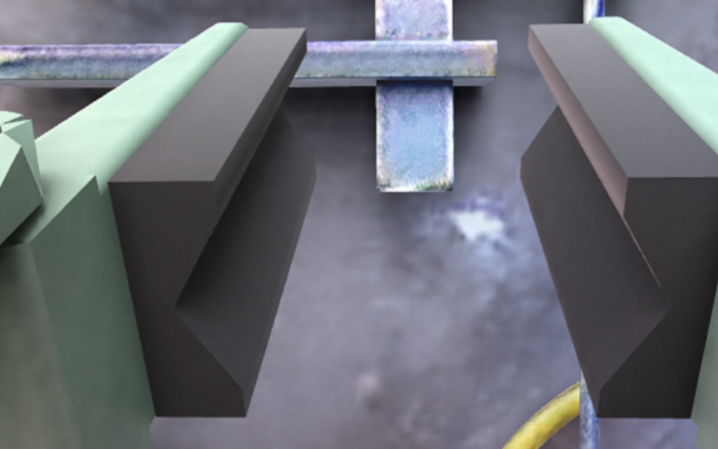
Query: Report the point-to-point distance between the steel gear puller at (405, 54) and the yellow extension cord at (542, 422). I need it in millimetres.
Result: 89
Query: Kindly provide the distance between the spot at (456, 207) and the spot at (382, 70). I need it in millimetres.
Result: 42
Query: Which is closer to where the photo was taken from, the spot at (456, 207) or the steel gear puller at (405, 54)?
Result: steel gear puller at (405, 54)
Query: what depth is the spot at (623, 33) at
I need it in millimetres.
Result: 84
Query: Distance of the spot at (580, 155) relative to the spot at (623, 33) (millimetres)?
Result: 15
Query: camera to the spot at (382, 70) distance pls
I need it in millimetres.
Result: 143
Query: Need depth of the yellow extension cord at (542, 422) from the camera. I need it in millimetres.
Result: 169
